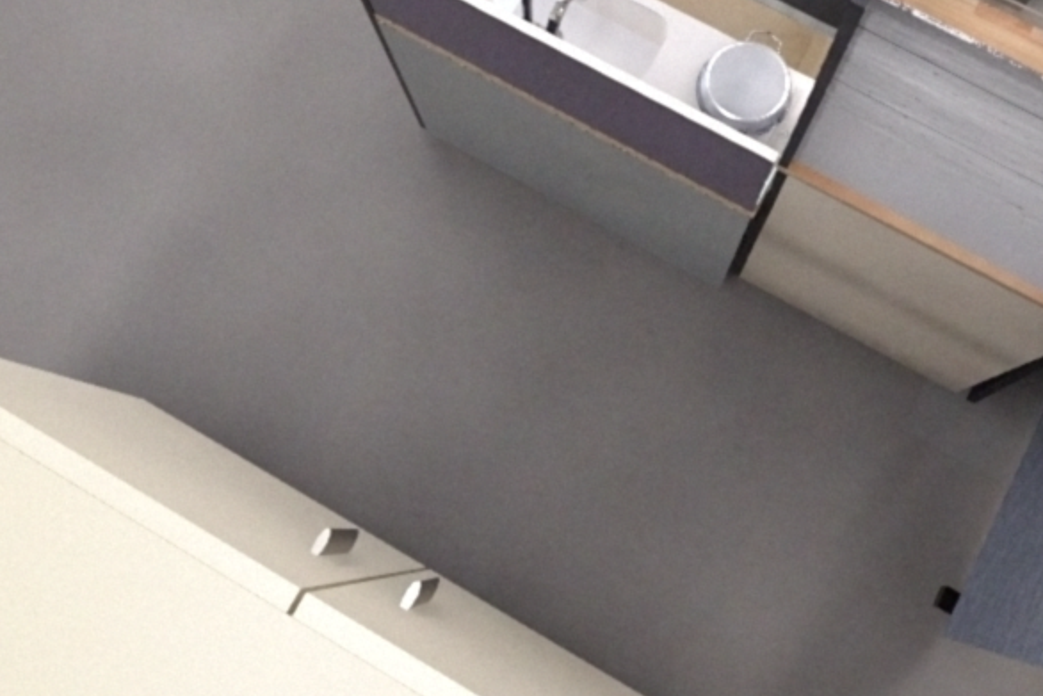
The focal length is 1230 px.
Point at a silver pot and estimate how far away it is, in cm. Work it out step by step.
Location: (739, 77)
Edge pixels: (697, 100), (790, 73)
Span in the image = sqrt((790 - 697)^2 + (100 - 73)^2) = 97 px
True span: about 9.7 cm
Distance from the camera = focal length * true span / span in the image = 1230 * 9.7 / 97 = 123.0 cm
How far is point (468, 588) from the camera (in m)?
1.64
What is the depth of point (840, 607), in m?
1.64
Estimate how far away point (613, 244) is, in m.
1.77
